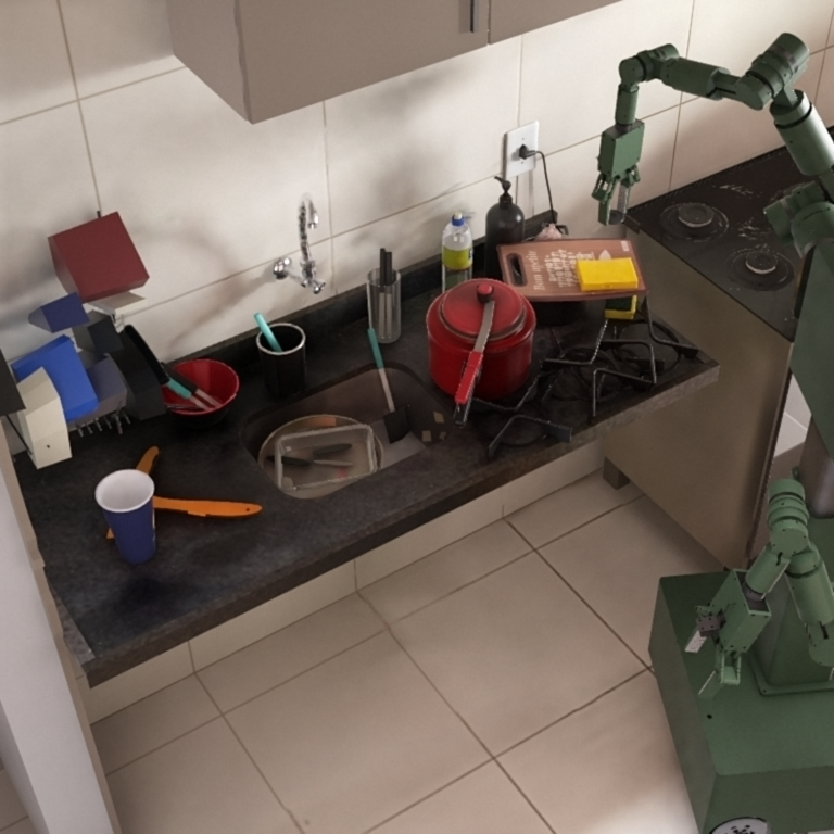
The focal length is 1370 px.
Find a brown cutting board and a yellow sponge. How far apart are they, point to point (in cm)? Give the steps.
Brown cutting board: pixel (556, 258), depth ≈ 295.3 cm
Yellow sponge: pixel (591, 270), depth ≈ 289.3 cm
Difference across the image ≈ 7.4 cm
Depth difference = 295.3 - 289.3 = 6.0 cm
Total distance = √(difference across the image² + depth difference²) = √(7.4² + 6.0²) = 9.5 cm
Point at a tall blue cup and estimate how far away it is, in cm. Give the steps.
Position in the image: (129, 491)
Opposite edges: (124, 470), (126, 561)
Size in pixels = √((126 - 124)² + (561 - 470)²) = 91 px
Actual size ≈ 17.2 cm
Depth = focal length × actual size / size in pixels = 1370 × 17.2 / 91 = 258.9 cm
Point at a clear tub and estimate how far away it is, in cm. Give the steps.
Position in the image: (287, 484)
Opposite edges: (274, 468), (375, 453)
Size in pixels = √((375 - 274)² + (468 - 453)²) = 102 px
Actual size ≈ 20.2 cm
Depth = focal length × actual size / size in pixels = 1370 × 20.2 / 102 = 271.3 cm
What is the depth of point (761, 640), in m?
2.993
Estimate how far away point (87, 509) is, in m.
2.595
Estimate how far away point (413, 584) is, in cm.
363.3
